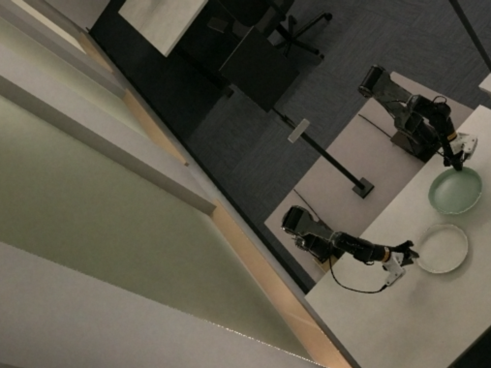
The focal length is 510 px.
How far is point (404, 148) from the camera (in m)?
2.10
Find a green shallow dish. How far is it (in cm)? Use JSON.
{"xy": [466, 191], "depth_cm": 178.6}
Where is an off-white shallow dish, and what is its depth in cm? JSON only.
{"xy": [444, 243], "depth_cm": 180.2}
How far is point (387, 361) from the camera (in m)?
1.78
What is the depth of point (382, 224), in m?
2.01
